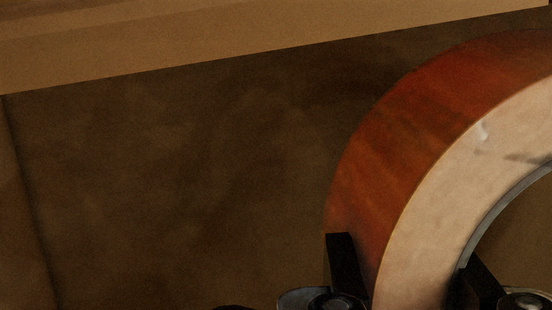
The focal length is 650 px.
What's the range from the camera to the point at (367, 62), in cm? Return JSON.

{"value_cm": 26.0}

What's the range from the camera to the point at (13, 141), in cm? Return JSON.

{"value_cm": 25.5}

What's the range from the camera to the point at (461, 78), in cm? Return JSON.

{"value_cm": 15.8}

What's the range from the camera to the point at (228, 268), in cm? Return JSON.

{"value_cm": 27.9}

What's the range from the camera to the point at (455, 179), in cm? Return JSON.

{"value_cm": 14.0}

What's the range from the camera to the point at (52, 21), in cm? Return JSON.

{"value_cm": 12.5}

